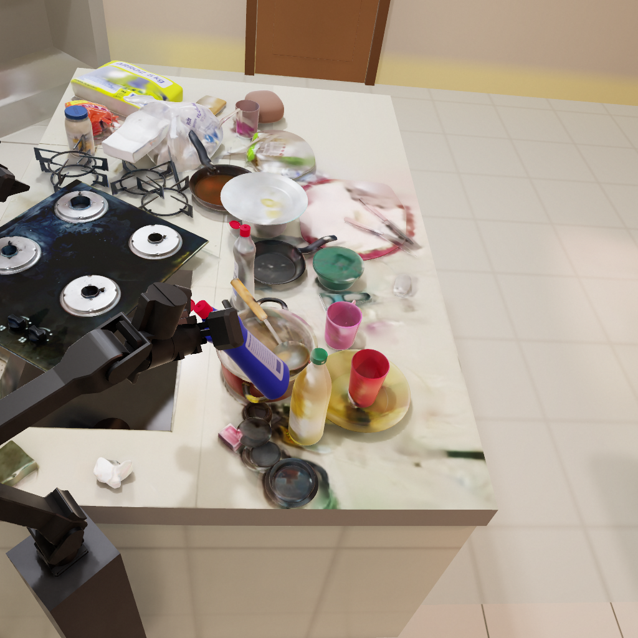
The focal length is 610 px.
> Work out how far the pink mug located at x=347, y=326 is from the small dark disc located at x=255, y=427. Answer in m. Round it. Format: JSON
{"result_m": 0.4}
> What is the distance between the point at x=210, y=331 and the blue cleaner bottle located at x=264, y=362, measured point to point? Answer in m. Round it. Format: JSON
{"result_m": 0.2}
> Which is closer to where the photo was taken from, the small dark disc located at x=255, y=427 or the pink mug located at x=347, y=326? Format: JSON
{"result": "small dark disc"}
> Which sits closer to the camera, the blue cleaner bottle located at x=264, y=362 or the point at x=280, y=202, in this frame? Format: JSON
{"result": "blue cleaner bottle located at x=264, y=362"}
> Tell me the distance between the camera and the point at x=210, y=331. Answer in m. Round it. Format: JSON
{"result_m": 0.9}
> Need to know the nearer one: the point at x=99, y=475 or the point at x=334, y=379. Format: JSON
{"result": "point at x=99, y=475"}
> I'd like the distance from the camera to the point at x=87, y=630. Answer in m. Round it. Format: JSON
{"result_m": 1.2}
